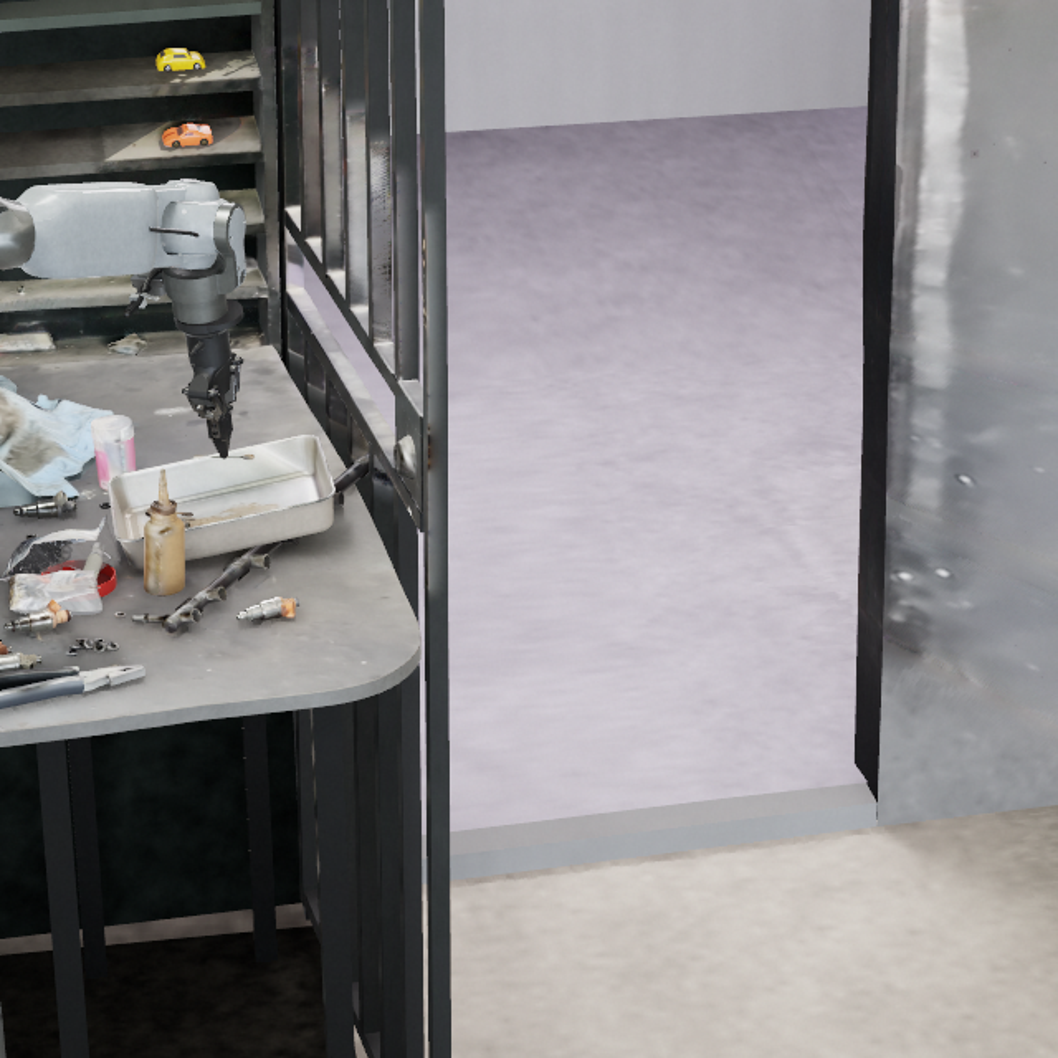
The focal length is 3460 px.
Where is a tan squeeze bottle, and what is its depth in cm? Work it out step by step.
Position in the image: (169, 536)
Opposite edges: (164, 515), (164, 596)
Span in pixels = 596 - 515 = 81 px
True span: about 9.8 cm
Depth = focal length * true span / span in pixels = 3460 * 9.8 / 81 = 418.6 cm
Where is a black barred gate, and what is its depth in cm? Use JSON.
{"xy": [321, 235], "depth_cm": 450.8}
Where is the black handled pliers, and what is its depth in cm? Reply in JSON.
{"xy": [45, 680], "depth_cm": 380.6}
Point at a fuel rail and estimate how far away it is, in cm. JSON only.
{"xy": [260, 552], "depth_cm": 410.4}
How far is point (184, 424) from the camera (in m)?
4.541
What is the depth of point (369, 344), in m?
4.285
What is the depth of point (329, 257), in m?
4.500
